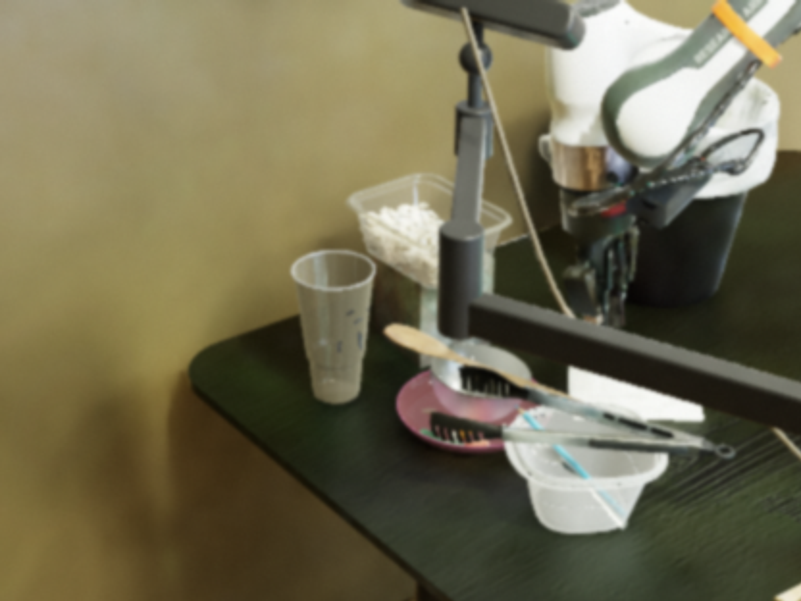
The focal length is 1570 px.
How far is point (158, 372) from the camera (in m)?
2.017
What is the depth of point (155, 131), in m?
1.861
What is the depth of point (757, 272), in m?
2.256
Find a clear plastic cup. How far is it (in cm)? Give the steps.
Location: (341, 338)
Edges: (329, 250), (356, 395)
Size in pixels = √((356 - 329)² + (395 - 250)²) = 147 px
True size ≈ 17.9 cm
Depth = focal length · true size / size in pixels = 1570 · 17.9 / 147 = 191.2 cm
